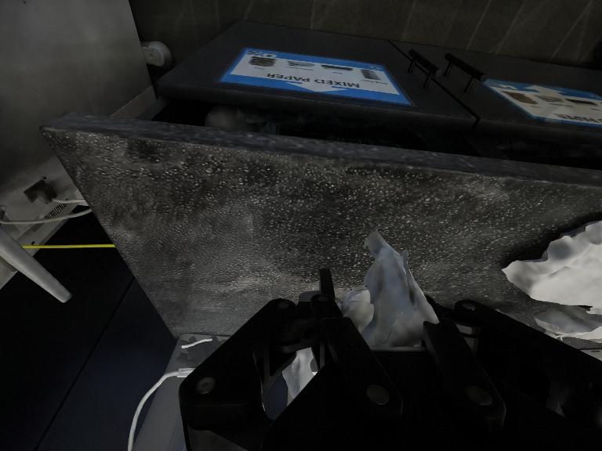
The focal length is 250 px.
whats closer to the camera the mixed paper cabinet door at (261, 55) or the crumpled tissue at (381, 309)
The crumpled tissue.

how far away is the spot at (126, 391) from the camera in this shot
Around 59.7 centimeters.

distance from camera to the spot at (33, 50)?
Around 50.6 centimeters.

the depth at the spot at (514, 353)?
Around 9.5 centimeters.

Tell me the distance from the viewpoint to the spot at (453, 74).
Around 54.6 centimeters.

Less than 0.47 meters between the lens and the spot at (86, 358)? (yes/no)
No.

